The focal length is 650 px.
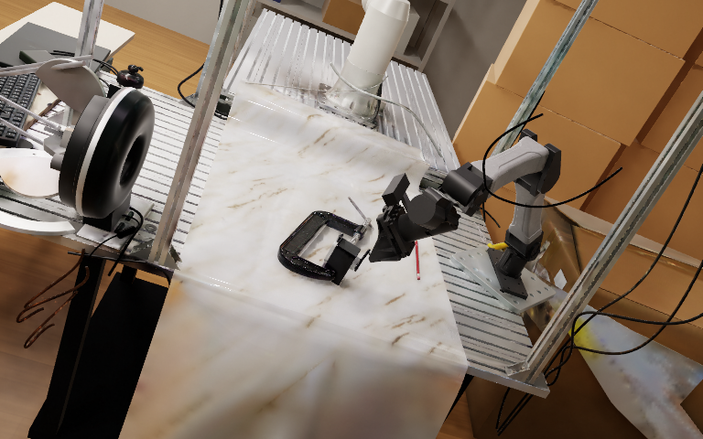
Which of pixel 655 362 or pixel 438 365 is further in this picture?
pixel 655 362

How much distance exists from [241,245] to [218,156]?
385mm

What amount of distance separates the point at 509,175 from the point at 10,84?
1.153 meters

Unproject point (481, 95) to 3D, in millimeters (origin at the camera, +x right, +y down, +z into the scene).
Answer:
(621, -595, 3135)

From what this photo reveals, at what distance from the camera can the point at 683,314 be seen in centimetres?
205.6

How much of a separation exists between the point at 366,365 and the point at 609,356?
1144 mm

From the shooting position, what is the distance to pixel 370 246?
1580 mm

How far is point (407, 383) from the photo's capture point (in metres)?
1.296

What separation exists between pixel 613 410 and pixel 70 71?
1968mm

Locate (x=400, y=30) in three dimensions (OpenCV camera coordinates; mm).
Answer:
(151, -583, 2019)

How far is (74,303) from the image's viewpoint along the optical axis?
133.7 centimetres

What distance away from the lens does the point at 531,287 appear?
66.95 inches

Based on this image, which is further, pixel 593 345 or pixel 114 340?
pixel 593 345

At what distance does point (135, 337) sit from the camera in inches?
73.87

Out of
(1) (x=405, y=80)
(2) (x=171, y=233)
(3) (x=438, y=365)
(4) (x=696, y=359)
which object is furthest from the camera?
(1) (x=405, y=80)

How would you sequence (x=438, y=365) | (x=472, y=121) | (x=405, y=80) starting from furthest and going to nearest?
(x=472, y=121) → (x=405, y=80) → (x=438, y=365)

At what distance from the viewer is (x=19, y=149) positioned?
132.4cm

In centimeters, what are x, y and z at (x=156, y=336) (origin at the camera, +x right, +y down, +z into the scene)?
(-36.3, 21.8, 122.2)

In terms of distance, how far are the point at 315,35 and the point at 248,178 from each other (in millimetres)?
1440

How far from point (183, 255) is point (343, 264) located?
323 millimetres

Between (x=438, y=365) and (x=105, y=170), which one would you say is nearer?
(x=105, y=170)

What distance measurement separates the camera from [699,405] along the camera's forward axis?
7.197 feet

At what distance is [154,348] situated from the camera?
4.021ft
